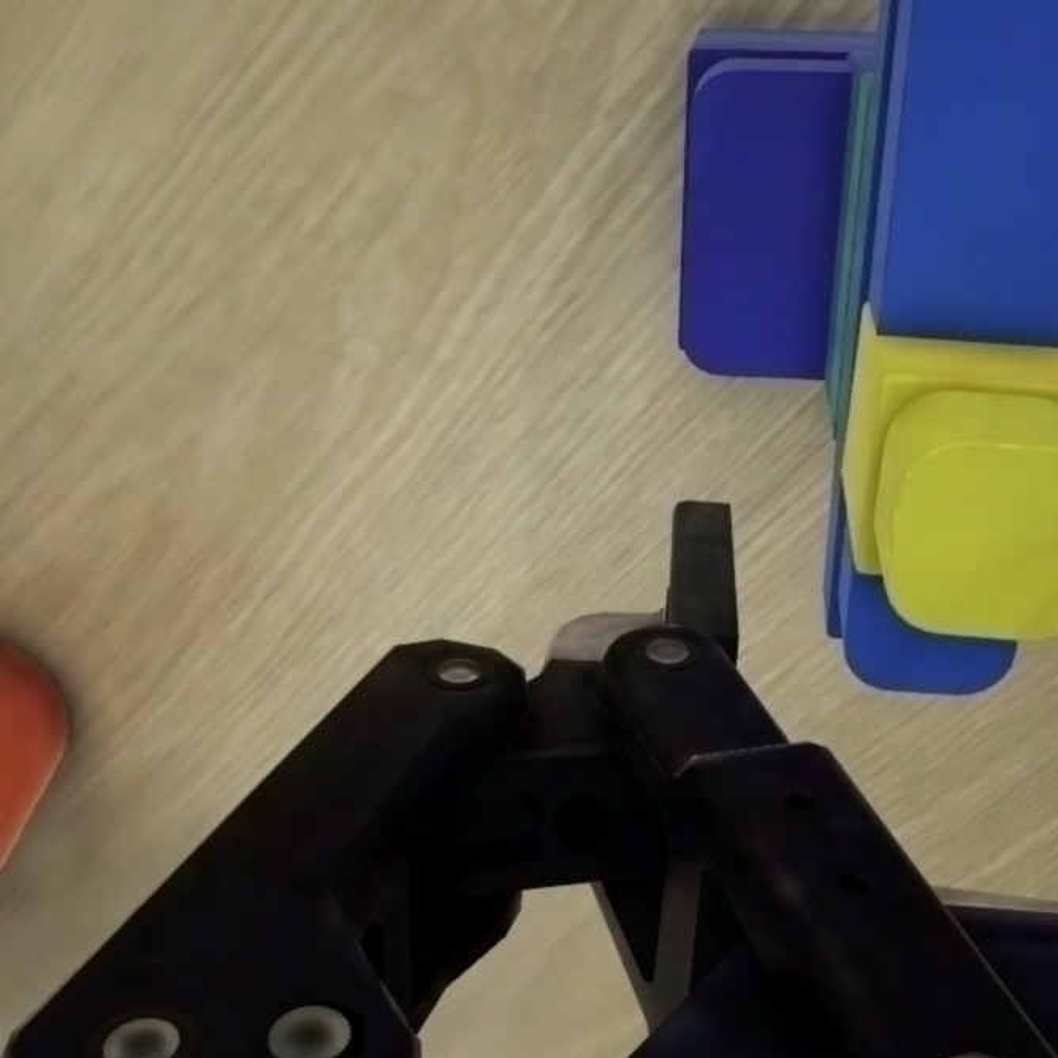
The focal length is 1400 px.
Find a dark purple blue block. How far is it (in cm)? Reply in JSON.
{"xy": [746, 262], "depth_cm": 28.2}
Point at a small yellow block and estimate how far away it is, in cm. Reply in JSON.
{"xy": [1004, 510], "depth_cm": 18.0}
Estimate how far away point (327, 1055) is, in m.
0.082
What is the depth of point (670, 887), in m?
0.113
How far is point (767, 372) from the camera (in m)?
0.292
